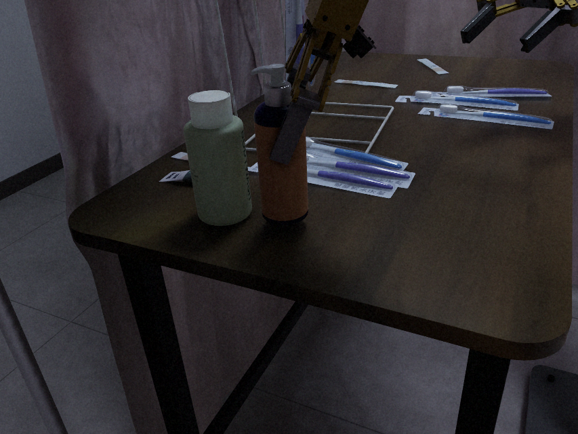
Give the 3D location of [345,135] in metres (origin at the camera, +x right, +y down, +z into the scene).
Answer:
(0.097, -0.140, 0.865)

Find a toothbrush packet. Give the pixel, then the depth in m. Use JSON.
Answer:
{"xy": [504, 104], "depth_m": 0.936}

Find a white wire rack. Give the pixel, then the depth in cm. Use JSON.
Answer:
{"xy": [377, 133], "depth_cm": 84.9}

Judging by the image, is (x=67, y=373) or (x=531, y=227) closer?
(x=531, y=227)

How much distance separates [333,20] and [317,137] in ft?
1.275

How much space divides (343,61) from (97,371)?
3.573 ft

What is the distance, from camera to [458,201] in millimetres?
649

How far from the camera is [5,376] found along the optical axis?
142.3cm

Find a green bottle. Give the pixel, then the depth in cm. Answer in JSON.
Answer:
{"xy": [219, 170], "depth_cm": 58.7}

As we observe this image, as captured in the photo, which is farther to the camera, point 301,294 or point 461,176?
point 461,176

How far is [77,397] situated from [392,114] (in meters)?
1.091

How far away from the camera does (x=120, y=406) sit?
130.9 centimetres

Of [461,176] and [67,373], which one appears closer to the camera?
[461,176]

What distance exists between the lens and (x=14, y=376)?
141.9cm

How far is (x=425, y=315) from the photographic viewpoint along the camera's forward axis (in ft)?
1.537

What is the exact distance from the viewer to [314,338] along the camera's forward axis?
1.481m

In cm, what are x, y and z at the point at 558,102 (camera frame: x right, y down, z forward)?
(50.6, -21.6, 94.7)

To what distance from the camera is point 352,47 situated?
0.506m

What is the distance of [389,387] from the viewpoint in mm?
1313

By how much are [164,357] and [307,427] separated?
1.871ft
